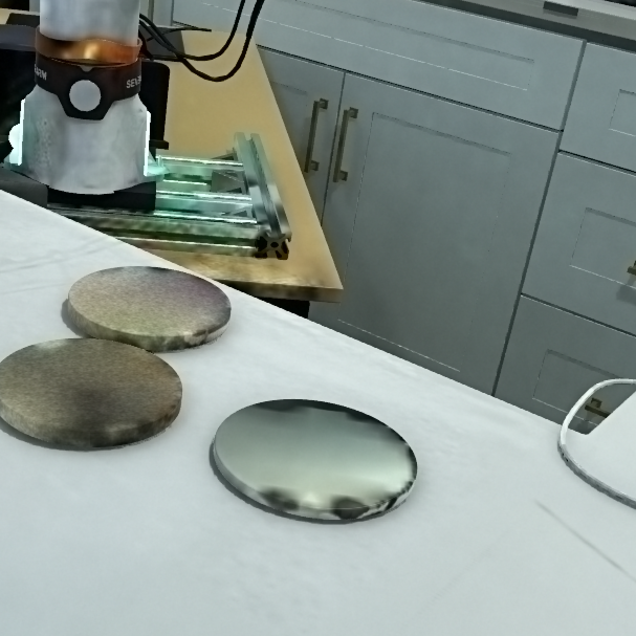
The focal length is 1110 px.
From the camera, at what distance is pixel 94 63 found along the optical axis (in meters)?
1.226

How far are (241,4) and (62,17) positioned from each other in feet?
0.631

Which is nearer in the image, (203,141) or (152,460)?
(152,460)

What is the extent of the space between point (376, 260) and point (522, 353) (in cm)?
35.9

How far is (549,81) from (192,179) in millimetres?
798

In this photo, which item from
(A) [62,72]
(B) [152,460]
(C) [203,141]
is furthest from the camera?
(C) [203,141]

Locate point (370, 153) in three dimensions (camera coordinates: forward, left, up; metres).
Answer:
(2.267, -0.101, 0.324)

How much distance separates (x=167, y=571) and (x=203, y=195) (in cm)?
96.7

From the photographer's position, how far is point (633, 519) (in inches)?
21.69

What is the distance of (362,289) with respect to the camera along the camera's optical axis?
2.368 m

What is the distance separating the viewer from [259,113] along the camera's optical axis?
72.88 inches

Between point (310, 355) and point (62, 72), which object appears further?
point (62, 72)

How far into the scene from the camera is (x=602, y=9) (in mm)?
1943

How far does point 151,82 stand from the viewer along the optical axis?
1.459 meters

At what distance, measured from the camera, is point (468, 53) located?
2.091 metres

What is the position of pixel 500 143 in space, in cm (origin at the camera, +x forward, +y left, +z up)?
(209.8, -32.7, 31.4)

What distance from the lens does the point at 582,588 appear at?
1.621 feet
